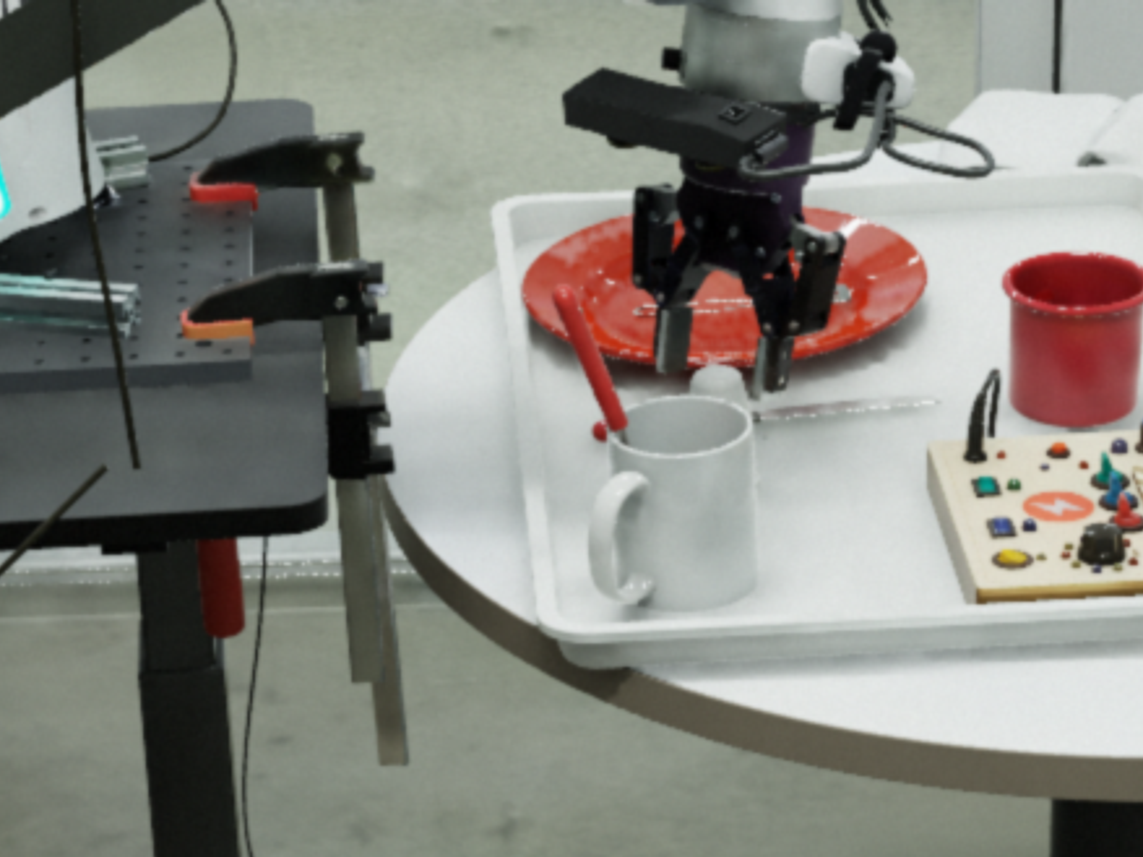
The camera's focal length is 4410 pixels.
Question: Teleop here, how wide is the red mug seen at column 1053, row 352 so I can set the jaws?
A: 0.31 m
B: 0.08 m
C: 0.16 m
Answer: B: 0.08 m

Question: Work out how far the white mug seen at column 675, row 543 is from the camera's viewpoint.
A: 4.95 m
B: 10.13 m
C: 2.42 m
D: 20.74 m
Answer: C: 2.42 m

